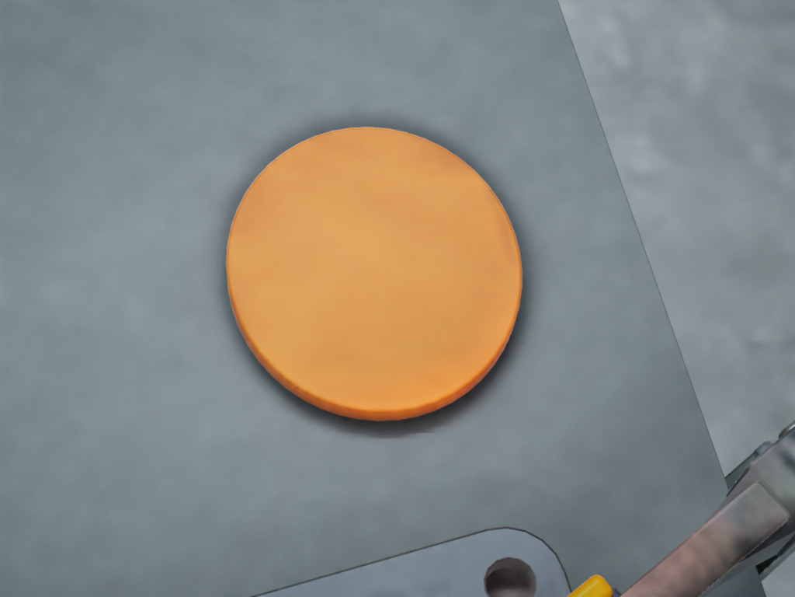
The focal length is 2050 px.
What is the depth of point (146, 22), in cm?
49.2
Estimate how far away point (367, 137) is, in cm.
47.6
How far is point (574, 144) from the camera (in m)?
0.487
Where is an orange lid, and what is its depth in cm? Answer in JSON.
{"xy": [420, 292], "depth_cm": 46.4}
